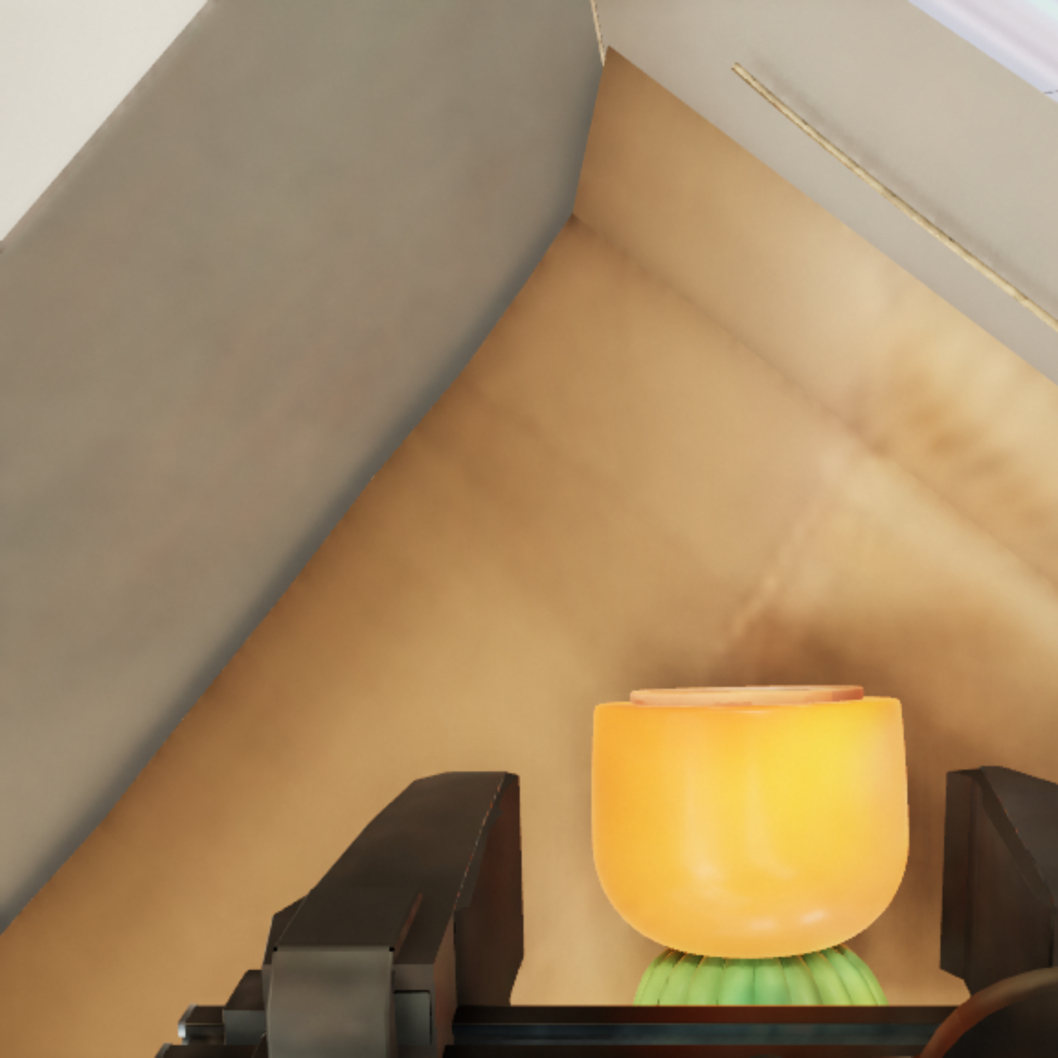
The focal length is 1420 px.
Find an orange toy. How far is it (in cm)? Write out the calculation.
Location: (798, 836)
Endpoints: (593, 844), (909, 844)
Apparent size = 909 - 593 = 316 px
Actual size ~ 3.5 cm
Depth = focal length * actual size / apparent size = 1420 * 3.5 / 316 = 15.7 cm
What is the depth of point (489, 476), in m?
0.19
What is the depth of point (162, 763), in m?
0.19
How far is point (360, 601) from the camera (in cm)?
19.0
